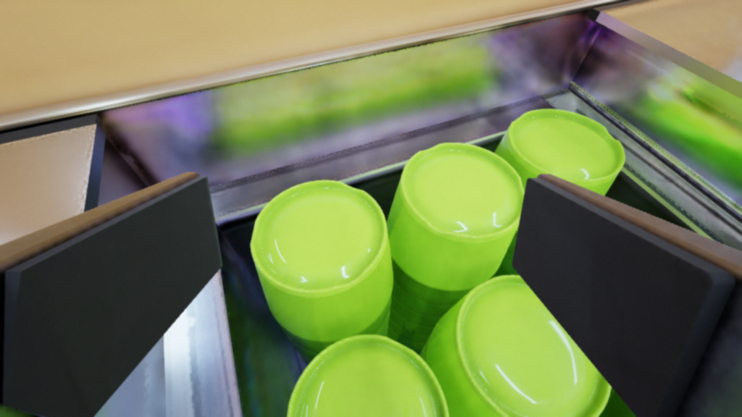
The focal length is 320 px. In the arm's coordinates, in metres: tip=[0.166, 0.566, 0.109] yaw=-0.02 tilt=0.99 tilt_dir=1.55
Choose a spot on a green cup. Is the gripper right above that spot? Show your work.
Green cup: pixel (348, 268)
Where the gripper would land: (368, 347)
Error right in the picture ≈ -0.013 m
Error up in the picture ≈ 0.039 m
Picture right, in the arm's axes = (cos(yaw), sin(yaw)) = (cos(-0.02), sin(-0.02)) = (1.000, -0.020)
Picture up, in the arm's axes = (-sin(yaw), cos(yaw)) = (0.020, 1.000)
Move = error right × picture right + error up × picture up = -0.013 × (1.000, -0.020) + 0.039 × (0.020, 1.000) = (-0.012, 0.039) m
Goal = tip + move = (0.166, 0.566) + (-0.012, 0.039) = (0.154, 0.605) m
Distance to move = √((-0.012)² + 0.039²) = 0.041 m
Lined up (within 0.02 m)? 0.041 ≥ 0.02, so no
